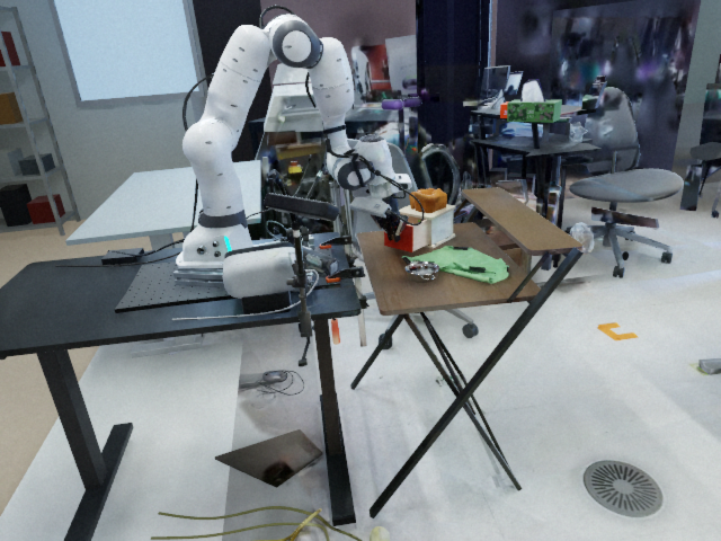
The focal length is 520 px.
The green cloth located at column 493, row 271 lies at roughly 154 cm from the camera.
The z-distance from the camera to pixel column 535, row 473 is 174 cm.
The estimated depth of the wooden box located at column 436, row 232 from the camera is 175 cm.
